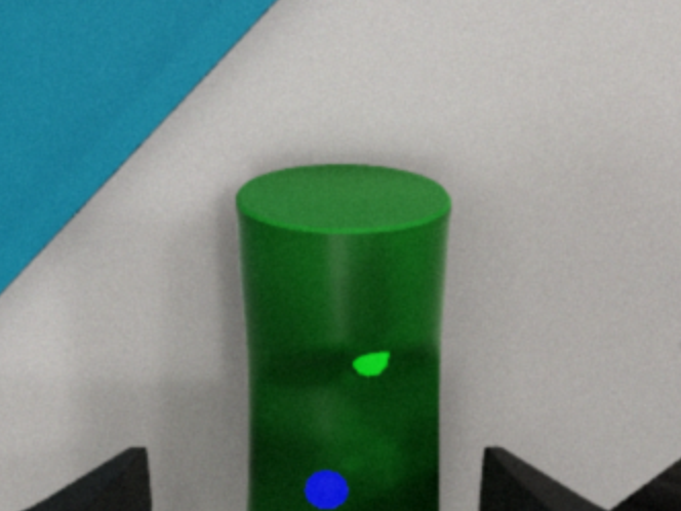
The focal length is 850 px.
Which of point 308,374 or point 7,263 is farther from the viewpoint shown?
point 7,263

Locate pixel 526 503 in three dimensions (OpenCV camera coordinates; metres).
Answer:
(0.025, 0.033, 0.115)

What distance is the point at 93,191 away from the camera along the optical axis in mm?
146

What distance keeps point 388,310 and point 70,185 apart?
62 millimetres

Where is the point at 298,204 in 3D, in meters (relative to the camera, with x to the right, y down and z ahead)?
(-0.006, -0.008, 0.127)

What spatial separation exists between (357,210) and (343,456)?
0.038m

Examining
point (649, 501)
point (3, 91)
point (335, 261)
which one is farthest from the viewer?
point (649, 501)

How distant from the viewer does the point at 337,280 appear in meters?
0.119

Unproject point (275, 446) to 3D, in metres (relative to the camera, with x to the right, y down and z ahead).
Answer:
(-0.010, 0.029, 0.131)

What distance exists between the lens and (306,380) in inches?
5.02

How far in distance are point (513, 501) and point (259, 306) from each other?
0.046 meters

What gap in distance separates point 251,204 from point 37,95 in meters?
0.044

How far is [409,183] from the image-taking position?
0.138 metres

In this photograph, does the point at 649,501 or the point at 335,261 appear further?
the point at 649,501

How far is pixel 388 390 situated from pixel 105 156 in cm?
6.2

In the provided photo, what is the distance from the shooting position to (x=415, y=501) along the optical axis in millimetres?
138

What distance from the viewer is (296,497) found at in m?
0.133

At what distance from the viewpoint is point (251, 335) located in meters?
0.129

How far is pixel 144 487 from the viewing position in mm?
137

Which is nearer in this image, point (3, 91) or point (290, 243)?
point (290, 243)

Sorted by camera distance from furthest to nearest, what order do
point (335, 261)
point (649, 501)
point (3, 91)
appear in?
point (649, 501)
point (3, 91)
point (335, 261)

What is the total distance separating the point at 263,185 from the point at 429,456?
5.1 centimetres

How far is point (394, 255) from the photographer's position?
0.120 m
